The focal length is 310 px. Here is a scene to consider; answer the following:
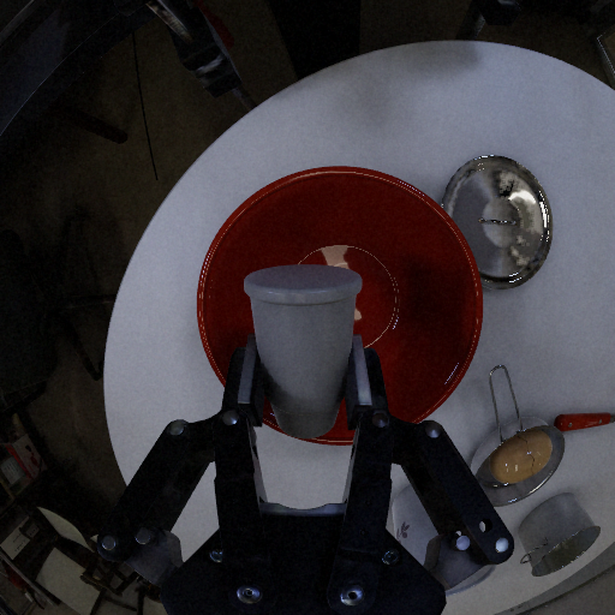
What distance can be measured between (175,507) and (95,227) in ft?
4.196

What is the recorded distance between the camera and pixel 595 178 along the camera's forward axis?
0.543ft

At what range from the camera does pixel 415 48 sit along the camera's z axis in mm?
166

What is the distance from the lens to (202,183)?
21.0 centimetres

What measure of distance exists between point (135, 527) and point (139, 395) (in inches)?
8.82

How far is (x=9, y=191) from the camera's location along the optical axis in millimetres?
1028

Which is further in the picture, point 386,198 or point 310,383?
point 386,198

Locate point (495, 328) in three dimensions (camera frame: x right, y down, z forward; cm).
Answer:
(14.5, 1.6, 20.8)

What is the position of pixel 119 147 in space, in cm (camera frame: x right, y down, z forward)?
(-71.9, -61.4, 92.3)

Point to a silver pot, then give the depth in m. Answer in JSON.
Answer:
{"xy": [549, 535], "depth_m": 0.199}

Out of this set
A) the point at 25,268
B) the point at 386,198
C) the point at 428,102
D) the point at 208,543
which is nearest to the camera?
the point at 208,543

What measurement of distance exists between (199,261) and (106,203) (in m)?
1.094

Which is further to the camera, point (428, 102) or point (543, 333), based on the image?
point (543, 333)

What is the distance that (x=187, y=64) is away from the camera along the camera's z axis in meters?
0.121

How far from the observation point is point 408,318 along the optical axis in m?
0.204

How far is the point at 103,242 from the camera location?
1.018 metres

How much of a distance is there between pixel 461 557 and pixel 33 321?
1008mm

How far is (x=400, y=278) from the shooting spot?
0.666ft

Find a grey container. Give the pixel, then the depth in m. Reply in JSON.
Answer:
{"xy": [293, 306], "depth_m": 0.102}

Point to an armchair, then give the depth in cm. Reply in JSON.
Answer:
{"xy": [43, 508], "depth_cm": 99.0}
